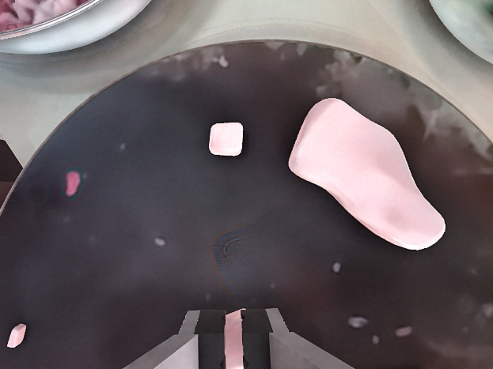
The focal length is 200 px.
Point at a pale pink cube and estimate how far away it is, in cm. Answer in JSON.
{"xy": [224, 144], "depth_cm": 9.8}
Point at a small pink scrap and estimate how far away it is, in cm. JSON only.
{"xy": [17, 333], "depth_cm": 9.8}
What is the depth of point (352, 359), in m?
0.100
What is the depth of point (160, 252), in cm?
10.5
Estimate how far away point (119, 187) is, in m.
0.108
